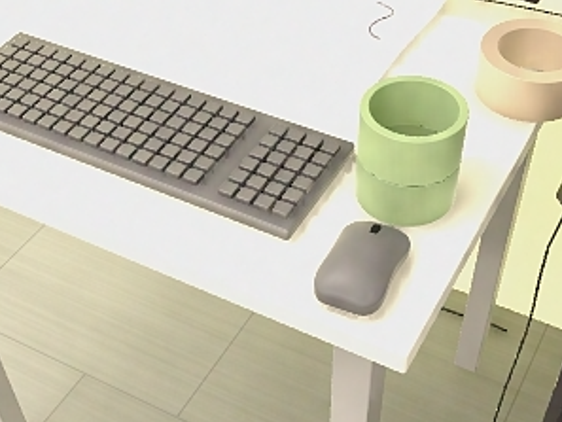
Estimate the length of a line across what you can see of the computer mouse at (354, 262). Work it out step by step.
Physical size ≈ 5.8 cm
Edge pixels: (330, 249), (391, 282)
Apparent size = √((391 − 330)² + (282 − 249)²) = 69 px
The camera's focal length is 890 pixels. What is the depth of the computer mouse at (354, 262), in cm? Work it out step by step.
Distance from the camera = focal length × physical size ÷ apparent size = 890 × 5.8 ÷ 69 = 74.8 cm
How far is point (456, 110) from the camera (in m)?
0.78
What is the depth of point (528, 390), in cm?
157.0
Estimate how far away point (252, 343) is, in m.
1.64
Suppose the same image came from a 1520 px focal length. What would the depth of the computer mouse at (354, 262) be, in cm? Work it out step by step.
Distance from the camera = focal length × physical size ÷ apparent size = 1520 × 5.8 ÷ 69 = 127.8 cm
